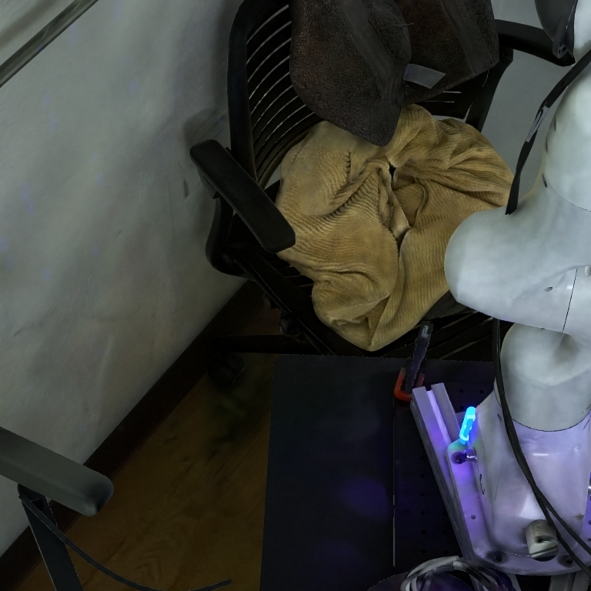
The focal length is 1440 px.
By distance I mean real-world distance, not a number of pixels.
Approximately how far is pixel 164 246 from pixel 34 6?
2.230ft

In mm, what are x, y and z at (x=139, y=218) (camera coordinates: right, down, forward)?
(-242, -120, 2242)

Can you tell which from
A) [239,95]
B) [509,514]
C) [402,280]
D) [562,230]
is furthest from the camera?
[402,280]

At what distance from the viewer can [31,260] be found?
2.02 metres

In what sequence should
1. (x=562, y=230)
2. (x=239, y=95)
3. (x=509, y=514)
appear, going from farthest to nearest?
(x=239, y=95), (x=509, y=514), (x=562, y=230)

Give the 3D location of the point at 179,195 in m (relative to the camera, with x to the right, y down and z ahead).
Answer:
(-0.187, -0.162, 2.325)

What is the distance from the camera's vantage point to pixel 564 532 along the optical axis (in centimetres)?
157.5

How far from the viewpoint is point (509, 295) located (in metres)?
1.39

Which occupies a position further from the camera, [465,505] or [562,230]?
[465,505]

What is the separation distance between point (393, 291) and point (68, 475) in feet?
3.10

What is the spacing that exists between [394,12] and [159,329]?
0.71 metres

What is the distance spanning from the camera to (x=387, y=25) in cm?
213.3

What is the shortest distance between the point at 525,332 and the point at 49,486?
1.695ft

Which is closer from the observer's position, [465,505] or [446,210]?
[465,505]

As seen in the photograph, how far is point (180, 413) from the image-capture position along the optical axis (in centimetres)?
268.9

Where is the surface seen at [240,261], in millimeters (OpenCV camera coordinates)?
(-87, -54, 2286)

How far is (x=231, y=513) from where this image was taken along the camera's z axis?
2560 mm

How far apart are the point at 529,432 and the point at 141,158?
849 millimetres

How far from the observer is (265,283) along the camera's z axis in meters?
2.26

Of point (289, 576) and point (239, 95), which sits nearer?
point (289, 576)

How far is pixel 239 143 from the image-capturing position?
211.3 cm

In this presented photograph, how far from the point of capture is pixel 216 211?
7.271 ft

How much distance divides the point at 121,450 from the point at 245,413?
0.25 metres
